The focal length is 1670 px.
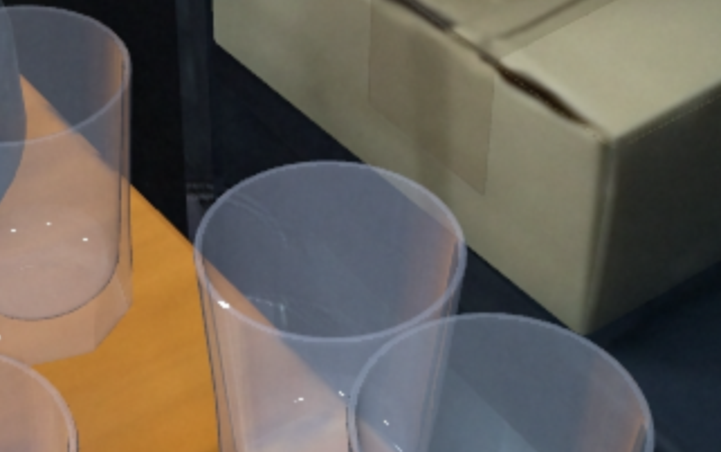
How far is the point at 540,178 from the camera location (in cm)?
38.7

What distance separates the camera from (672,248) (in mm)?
403

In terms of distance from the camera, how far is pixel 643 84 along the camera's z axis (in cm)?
37.7

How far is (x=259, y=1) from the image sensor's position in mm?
458

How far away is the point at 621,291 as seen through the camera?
399 mm

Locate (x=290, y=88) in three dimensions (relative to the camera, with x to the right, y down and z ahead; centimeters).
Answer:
(-1.9, -3.8, 46.4)

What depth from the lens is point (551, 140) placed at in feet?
1.240

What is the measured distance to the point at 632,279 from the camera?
0.399 metres

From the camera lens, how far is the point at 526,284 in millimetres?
410

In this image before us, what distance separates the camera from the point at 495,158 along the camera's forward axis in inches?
15.69
